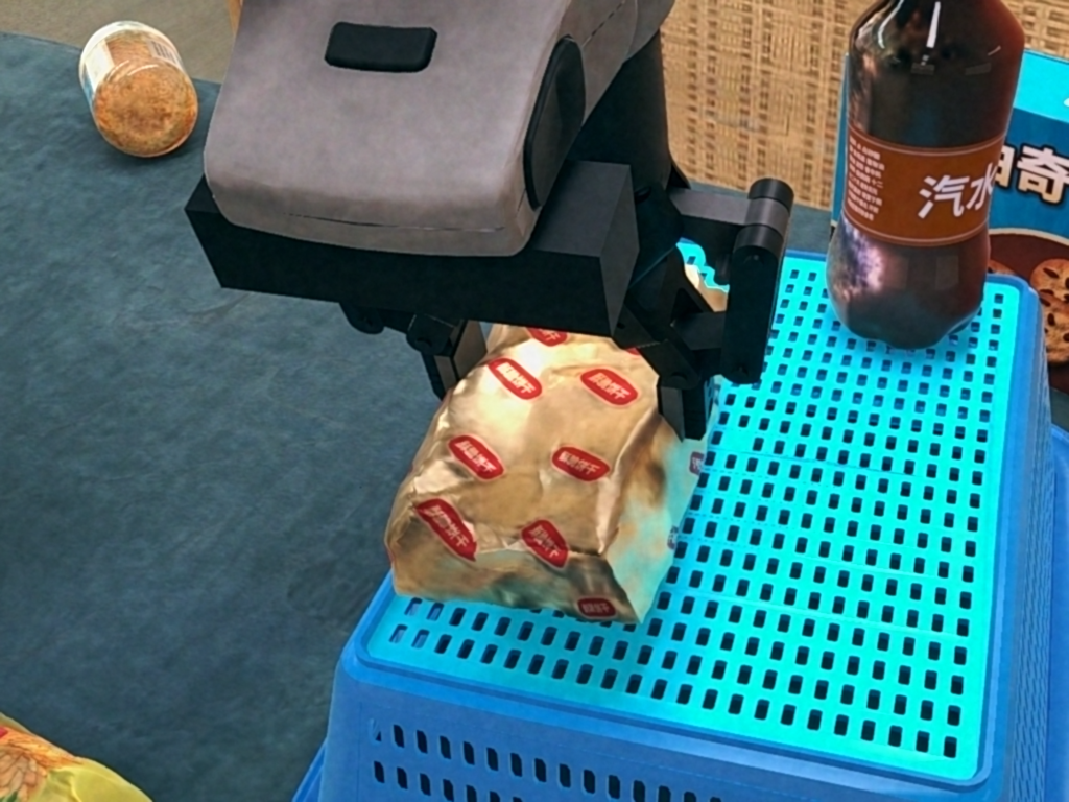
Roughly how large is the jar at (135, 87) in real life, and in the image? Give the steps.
Real span ≈ 8.8 cm
Opposite edges: (109, 35), (167, 151)
Span in pixels = √((167 - 109)² + (151 - 35)²) = 130 px
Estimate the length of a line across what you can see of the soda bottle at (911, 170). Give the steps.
Real span ≈ 5.2 cm
Opposite edges: (845, 164), (994, 179)
Span in pixels = √((994 - 845)² + (179 - 164)²) = 150 px
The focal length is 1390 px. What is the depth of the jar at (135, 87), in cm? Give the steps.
Depth = focal length × real span / span in pixels = 1390 × 8.8 / 130 = 94.1 cm
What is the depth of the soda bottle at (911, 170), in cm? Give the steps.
Depth = focal length × real span / span in pixels = 1390 × 5.2 / 150 = 48.2 cm
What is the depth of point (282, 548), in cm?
61.8
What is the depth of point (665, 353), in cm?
39.4
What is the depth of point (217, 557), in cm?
61.6
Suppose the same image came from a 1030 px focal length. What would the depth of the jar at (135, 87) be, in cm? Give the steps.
Depth = focal length × real span / span in pixels = 1030 × 8.8 / 130 = 69.7 cm
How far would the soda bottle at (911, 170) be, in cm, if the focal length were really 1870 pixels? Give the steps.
Depth = focal length × real span / span in pixels = 1870 × 5.2 / 150 = 64.8 cm
